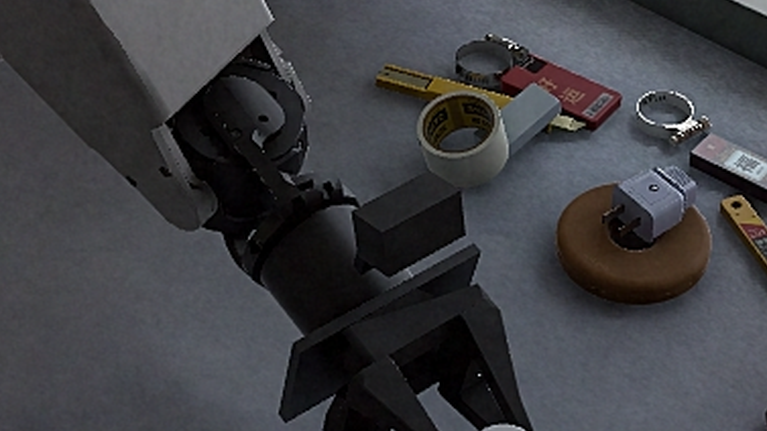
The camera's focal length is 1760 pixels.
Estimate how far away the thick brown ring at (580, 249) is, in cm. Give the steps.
Actual span: about 8.5 cm
Edge pixels: (557, 225), (705, 270)
Apparent span = sqrt((705 - 557)^2 + (270 - 225)^2) = 155 px
Depth = focal length * actual span / apparent span = 1760 * 8.5 / 155 = 96.5 cm
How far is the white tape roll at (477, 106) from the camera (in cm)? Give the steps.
Actual span: about 5.6 cm
Edge pixels: (448, 93), (478, 184)
Apparent span = sqrt((478 - 448)^2 + (184 - 93)^2) = 96 px
Depth = focal length * actual span / apparent span = 1760 * 5.6 / 96 = 102.7 cm
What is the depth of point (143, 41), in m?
0.787
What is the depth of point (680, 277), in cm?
94.6
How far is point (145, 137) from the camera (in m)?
0.806
